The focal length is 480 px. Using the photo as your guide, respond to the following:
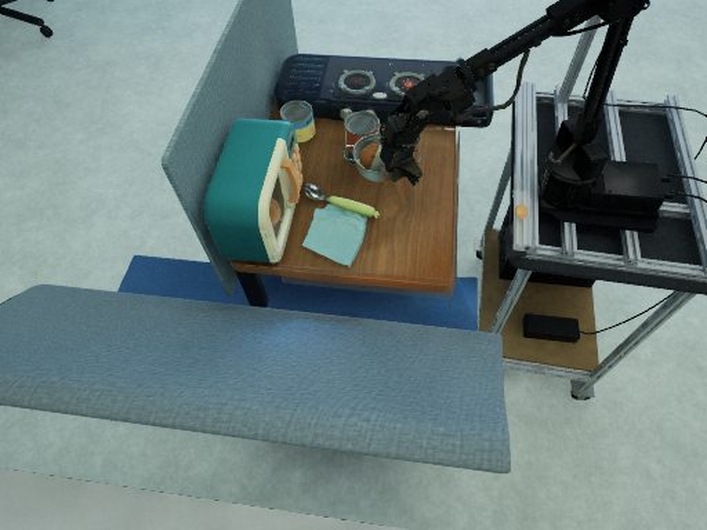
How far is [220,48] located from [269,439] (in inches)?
24.03

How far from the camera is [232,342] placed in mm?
689

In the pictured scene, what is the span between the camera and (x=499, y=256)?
144.5 centimetres

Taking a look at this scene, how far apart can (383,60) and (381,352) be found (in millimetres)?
711

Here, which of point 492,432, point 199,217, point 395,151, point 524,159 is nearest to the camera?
point 492,432

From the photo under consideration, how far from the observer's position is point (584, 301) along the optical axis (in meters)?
1.37

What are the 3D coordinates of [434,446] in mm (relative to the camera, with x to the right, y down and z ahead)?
(86, 193, 514)

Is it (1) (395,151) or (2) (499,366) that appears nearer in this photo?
(2) (499,366)

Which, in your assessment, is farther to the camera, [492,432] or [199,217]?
[199,217]

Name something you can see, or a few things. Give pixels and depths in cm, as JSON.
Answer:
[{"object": "blue cloth", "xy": [332, 228], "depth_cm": 88.2}, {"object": "teal toy oven", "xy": [240, 178], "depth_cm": 75.1}, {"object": "spoon", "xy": [366, 210], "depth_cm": 89.1}]

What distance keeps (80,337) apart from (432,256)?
56.1 centimetres

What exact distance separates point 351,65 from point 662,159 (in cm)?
68.7

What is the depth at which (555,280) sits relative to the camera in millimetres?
1383

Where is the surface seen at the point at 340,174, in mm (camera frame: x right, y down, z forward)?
(-26, -180, 963)

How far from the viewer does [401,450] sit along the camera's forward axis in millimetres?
513

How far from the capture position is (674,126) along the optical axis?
100.8cm

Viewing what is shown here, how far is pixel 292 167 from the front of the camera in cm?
81.3

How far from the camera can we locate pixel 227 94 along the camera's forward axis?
83.0 cm
